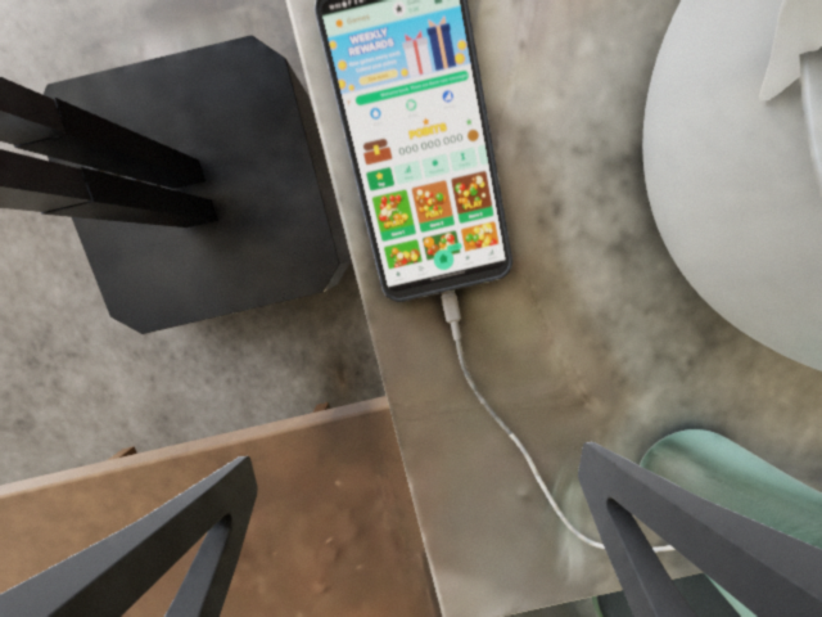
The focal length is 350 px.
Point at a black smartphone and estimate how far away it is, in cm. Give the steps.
Location: (405, 91)
Edge pixels: (349, 153), (489, 121)
Span in the image = √((489 − 349)² + (153 − 121)²) = 144 px
Physical span ≈ 7.9 cm
Distance = focal length × physical span ÷ span in the image = 350 × 7.9 ÷ 144 = 19.2 cm
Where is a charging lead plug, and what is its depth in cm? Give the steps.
Location: (450, 296)
Edge pixels: (447, 291), (457, 339)
Span in the image = √((457 − 447)² + (339 − 291)²) = 49 px
Physical span ≈ 3.0 cm
Distance = focal length × physical span ÷ span in the image = 350 × 3.0 ÷ 49 = 21.4 cm
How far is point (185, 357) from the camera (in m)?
1.16
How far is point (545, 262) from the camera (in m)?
0.22
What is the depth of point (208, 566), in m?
0.08
